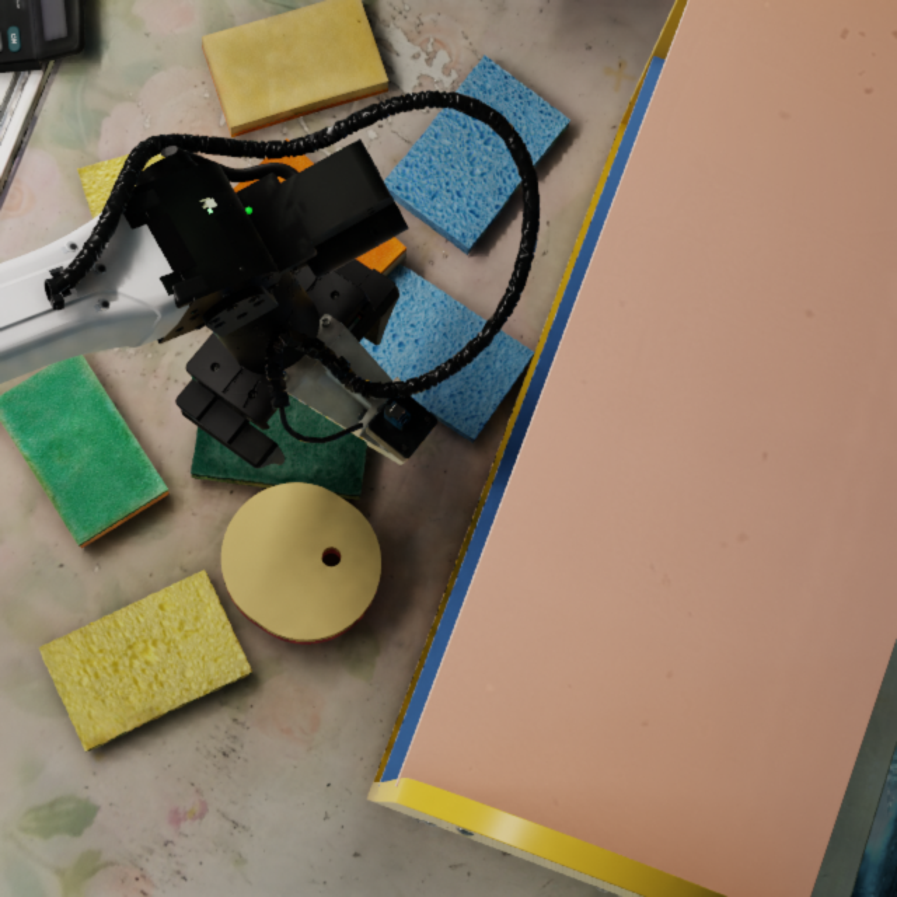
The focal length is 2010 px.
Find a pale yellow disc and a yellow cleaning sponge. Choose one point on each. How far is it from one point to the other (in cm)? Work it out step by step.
Pale yellow disc: pixel (276, 538), depth ≈ 132.0 cm
Yellow cleaning sponge: pixel (142, 686), depth ≈ 131.6 cm
Gap across the image ≈ 13.0 cm
Depth gap = 132.0 − 131.6 = 0.4 cm
Straight-line distance = √(gap across the image² + depth gap²) = √(13.0² + 0.4²) = 13.0 cm
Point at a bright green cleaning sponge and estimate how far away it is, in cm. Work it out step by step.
Position in the image: (34, 414)
Opposite edges: (33, 374), (125, 521)
Size in the image = √((125 − 33)² + (521 − 374)²) = 173 px
Real size ≈ 11.7 cm
Depth = focal length × real size / size in the image = 2010 × 11.7 / 173 = 135.9 cm
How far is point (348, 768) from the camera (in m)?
1.332
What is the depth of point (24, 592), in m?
1.337
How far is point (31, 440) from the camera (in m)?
1.333
